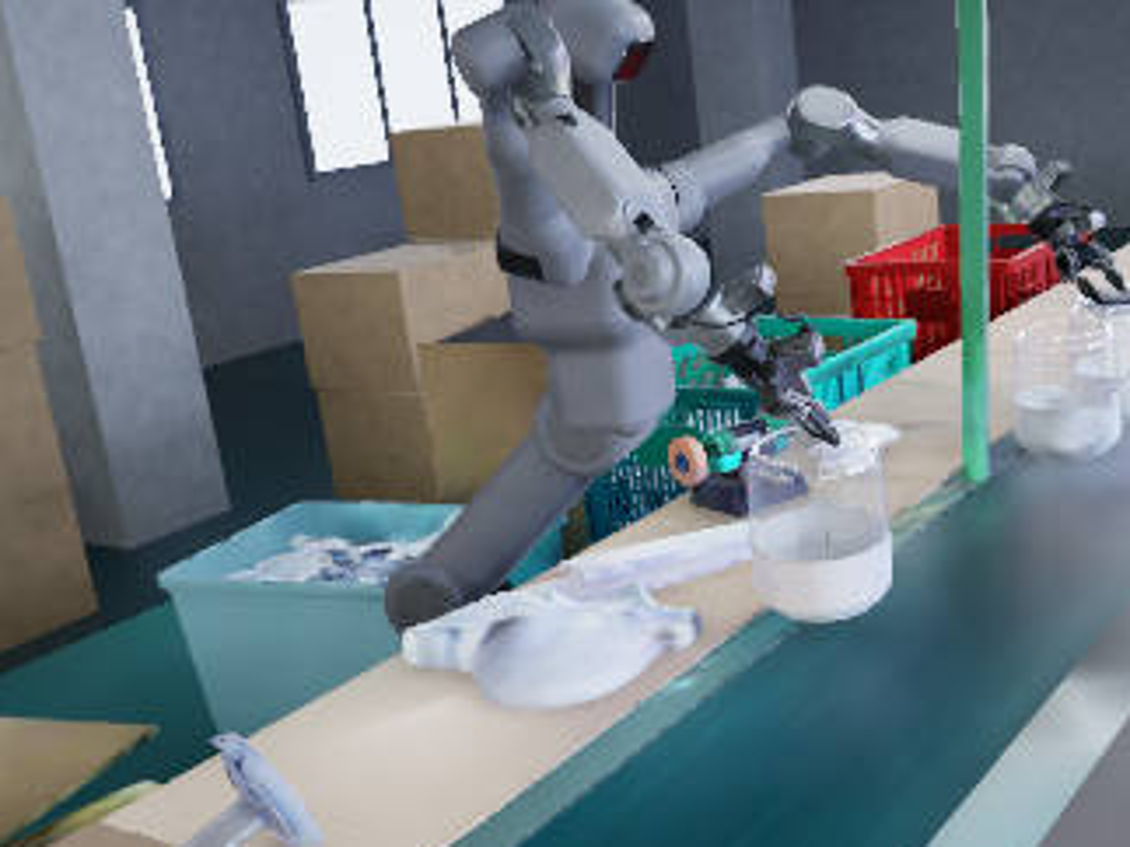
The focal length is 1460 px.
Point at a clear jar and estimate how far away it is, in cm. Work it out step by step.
Pixel: (837, 537)
Edge pixels: (749, 530), (888, 517)
Size in the image = sqrt((888 - 749)^2 + (530 - 517)^2) = 140 px
Actual size ≈ 16.1 cm
Depth = focal length * actual size / size in the image = 1460 * 16.1 / 140 = 167.9 cm
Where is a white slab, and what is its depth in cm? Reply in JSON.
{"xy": [627, 554], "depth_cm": 201.1}
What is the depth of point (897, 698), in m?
1.556
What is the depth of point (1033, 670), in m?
1.586
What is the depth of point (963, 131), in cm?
209.4
